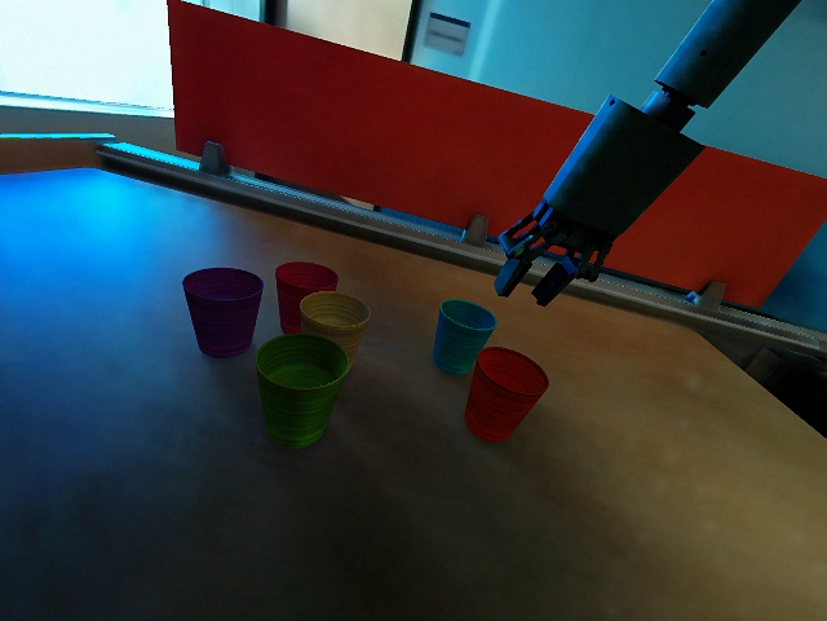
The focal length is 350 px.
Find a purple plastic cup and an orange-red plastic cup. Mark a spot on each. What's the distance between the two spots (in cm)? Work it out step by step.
Purple plastic cup: at (224, 302), depth ≈ 34.8 cm
Orange-red plastic cup: at (505, 406), depth ≈ 34.4 cm
Offset in the image plane ≈ 29.9 cm
Depth offset = 34.8 − 34.4 = 0.4 cm
Distance = √(offset in the image plane² + depth offset²) = √(29.9² + 0.4²) = 29.9 cm
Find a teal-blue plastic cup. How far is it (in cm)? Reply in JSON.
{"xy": [454, 349], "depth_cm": 44.4}
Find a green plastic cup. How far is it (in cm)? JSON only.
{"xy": [308, 390], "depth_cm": 27.0}
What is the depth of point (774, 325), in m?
0.920
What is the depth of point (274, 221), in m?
0.832
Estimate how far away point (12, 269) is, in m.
0.442
